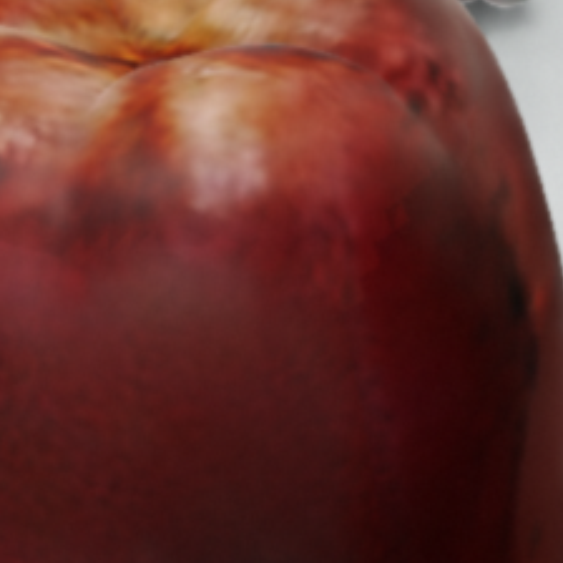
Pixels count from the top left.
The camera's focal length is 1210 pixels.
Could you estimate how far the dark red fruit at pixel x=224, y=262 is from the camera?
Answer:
Roughly 6.5cm.
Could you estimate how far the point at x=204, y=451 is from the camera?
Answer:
Roughly 6.8cm.
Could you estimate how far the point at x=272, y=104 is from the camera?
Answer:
Roughly 6.8cm.
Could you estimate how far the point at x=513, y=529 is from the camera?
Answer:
Roughly 8.2cm.
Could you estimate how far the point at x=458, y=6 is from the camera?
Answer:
Roughly 8.2cm.
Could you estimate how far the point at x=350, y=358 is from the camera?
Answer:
Roughly 6.8cm.
